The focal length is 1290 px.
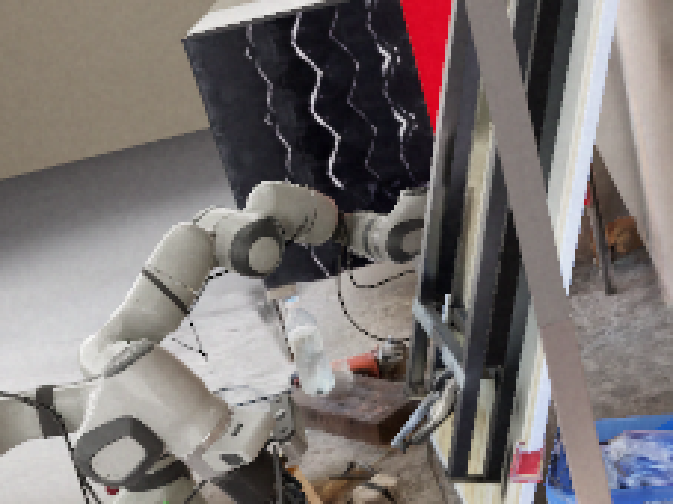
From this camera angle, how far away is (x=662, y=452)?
5.907ft

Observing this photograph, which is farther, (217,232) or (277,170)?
(277,170)

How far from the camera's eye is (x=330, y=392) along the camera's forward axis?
2.771 m

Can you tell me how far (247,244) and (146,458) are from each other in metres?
0.924

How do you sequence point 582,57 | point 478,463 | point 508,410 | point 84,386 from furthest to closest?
point 478,463 > point 508,410 > point 582,57 > point 84,386

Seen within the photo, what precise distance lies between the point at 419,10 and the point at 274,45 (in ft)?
1.055

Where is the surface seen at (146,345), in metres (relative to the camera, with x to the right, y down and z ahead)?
(-0.220, 0.109, 1.502)

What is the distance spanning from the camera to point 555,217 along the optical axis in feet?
6.313

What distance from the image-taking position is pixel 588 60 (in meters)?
1.835

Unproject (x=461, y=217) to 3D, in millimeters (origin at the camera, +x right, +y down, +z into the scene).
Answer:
(226, -62, 2344)

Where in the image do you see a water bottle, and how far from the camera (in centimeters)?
[306, 339], 272.1 centimeters

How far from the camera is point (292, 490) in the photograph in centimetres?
159.6

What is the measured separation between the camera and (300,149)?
9.525 feet

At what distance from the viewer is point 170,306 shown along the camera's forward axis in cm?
236.7

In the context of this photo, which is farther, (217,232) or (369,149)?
(369,149)

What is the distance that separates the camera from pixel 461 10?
2.222 meters

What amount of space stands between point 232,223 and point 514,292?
2.127 ft

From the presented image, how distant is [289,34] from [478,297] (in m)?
1.024
